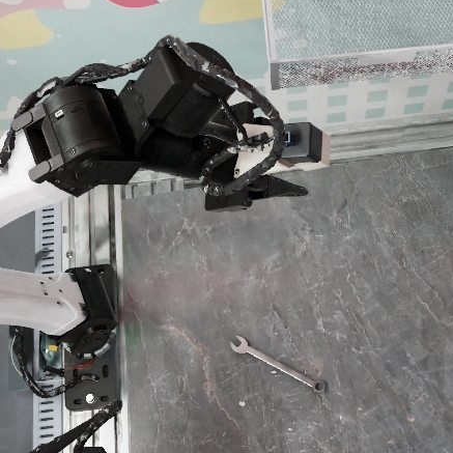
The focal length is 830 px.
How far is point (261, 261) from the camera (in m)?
1.18
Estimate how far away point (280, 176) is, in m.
1.23
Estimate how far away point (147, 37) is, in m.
1.05
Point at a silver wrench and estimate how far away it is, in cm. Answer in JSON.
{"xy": [244, 344], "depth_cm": 112.7}
